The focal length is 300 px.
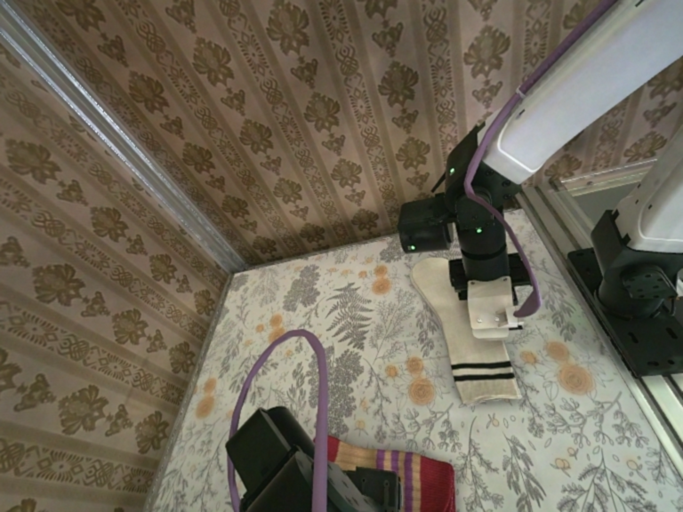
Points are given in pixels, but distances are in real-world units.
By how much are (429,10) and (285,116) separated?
0.926 ft

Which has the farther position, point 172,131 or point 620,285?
point 172,131

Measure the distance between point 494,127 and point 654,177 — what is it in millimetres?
172

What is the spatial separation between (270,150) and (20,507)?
634 mm

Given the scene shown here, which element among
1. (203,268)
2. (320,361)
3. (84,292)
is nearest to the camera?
(320,361)

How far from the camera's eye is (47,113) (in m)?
0.506

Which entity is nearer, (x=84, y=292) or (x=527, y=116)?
(x=527, y=116)

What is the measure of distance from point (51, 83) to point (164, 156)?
0.189 meters

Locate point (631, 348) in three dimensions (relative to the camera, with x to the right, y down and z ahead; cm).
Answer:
(36.9, 11.8, 38.7)

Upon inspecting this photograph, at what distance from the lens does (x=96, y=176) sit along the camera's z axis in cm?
56.1

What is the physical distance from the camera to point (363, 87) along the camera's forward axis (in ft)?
1.730

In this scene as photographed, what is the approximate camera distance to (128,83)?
1.755ft

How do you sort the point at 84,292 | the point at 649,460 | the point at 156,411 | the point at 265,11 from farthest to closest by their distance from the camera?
the point at 156,411, the point at 84,292, the point at 265,11, the point at 649,460

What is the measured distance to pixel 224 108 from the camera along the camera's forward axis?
1.839 feet

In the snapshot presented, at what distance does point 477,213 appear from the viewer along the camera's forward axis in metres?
0.318

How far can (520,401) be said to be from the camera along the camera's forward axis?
41.3cm

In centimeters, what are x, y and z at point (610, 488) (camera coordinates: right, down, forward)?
(29.4, 25.4, 33.3)

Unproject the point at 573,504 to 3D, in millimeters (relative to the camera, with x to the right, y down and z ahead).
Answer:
(255, 273, 335)

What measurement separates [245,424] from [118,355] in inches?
16.74

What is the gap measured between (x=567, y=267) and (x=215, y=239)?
757 millimetres

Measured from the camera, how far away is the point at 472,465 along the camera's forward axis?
0.386 meters

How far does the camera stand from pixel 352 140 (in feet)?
1.960
